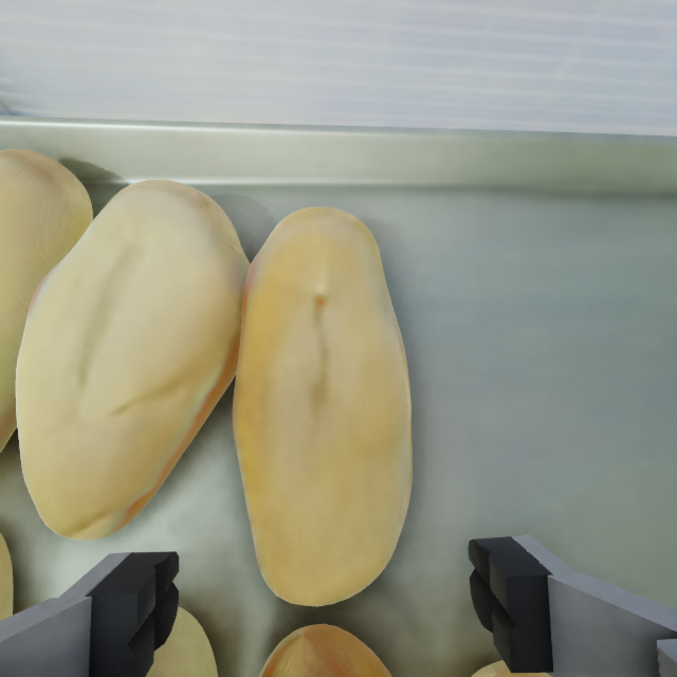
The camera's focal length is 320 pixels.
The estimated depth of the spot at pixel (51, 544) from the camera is 12.0 cm.
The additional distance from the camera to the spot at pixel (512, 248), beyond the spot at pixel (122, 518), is 5.3 cm.
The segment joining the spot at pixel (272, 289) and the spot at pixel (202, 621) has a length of 12.1 cm.
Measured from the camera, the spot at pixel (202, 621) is 11.5 cm away.
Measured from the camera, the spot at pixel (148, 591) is 6.5 cm away.
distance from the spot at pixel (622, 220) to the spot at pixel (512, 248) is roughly 6.4 cm
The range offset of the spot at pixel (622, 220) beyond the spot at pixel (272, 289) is 5.2 cm.
